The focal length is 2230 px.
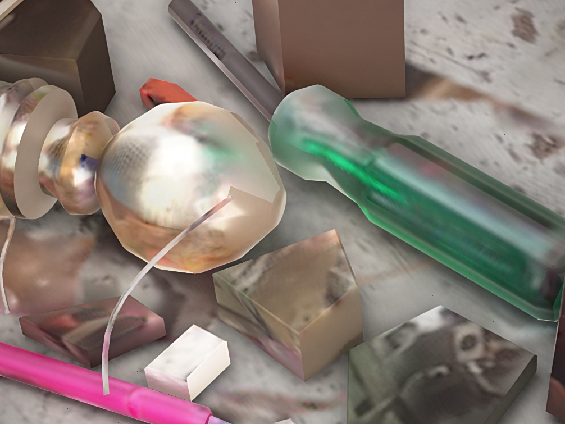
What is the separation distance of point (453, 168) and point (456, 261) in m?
0.024

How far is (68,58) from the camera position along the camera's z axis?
1.945ft

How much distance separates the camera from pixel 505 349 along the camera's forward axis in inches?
21.94

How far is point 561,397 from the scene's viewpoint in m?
0.543

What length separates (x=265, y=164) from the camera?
0.566 metres

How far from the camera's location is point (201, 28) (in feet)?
2.054

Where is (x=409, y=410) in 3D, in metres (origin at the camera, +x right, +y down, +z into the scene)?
(0.031, 0.049, 0.550)

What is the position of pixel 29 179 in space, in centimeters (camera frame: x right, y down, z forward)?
(-6.6, -0.8, 57.9)

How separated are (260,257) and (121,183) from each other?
0.040 meters

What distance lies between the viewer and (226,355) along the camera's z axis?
565 mm

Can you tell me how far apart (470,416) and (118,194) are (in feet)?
0.341

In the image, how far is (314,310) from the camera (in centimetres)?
55.0

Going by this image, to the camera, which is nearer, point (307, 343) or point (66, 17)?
point (307, 343)

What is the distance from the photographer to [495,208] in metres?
0.561

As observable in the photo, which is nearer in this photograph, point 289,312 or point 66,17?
point 289,312
